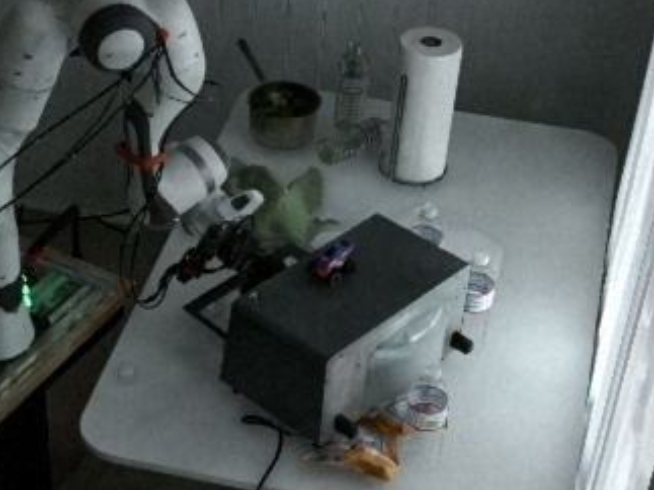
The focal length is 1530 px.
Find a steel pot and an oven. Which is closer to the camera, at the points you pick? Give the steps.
Steel pot: pixel (282, 134), depth ~ 308.5 cm
Oven: pixel (387, 314), depth ~ 239.5 cm
Depths: 239.5 < 308.5
Answer: oven
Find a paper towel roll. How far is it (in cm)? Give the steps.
Pixel: (428, 96)
Edges: (413, 180), (432, 28)
Apparent size = sqrt((432 - 413)**2 + (180 - 28)**2) = 153 px
Actual size ~ 29.3 cm
Distance from the camera = focal length * actual size / apparent size = 1530 * 29.3 / 153 = 293.0 cm
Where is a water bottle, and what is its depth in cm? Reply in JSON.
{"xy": [428, 434], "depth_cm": 235.7}
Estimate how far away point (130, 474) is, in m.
3.471
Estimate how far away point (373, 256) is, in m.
2.511
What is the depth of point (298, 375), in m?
2.383
